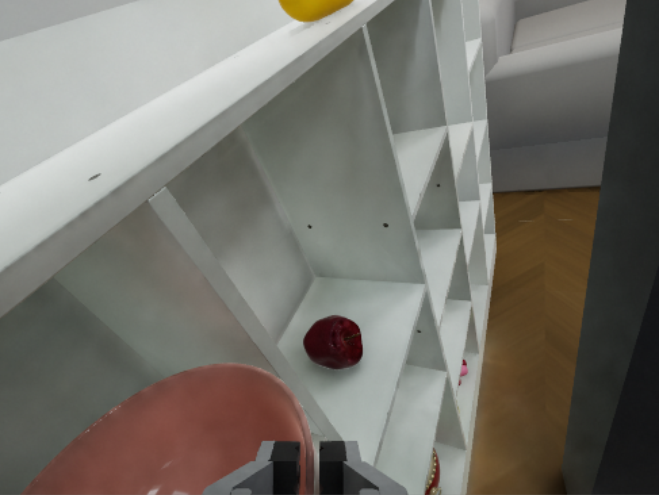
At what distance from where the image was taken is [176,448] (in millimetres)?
205

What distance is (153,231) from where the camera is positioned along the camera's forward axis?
0.163 metres

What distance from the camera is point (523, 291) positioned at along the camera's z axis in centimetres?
127.8

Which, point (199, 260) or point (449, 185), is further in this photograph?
point (449, 185)

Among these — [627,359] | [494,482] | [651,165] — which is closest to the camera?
[651,165]

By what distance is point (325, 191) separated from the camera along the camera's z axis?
481mm

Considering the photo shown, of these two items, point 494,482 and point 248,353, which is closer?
point 248,353

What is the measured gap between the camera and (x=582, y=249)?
4.370 ft

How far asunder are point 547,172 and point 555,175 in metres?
0.035

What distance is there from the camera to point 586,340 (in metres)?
0.517

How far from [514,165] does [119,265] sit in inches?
68.49

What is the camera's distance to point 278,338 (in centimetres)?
54.1

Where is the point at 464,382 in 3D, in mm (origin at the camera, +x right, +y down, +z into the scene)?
(384, 383, 1006)

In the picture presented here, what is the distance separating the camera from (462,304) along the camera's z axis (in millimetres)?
917

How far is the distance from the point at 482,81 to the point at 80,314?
1169mm

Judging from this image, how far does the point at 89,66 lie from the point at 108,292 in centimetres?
20.4

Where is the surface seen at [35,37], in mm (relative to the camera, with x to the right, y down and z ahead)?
(-229, -164, 269)
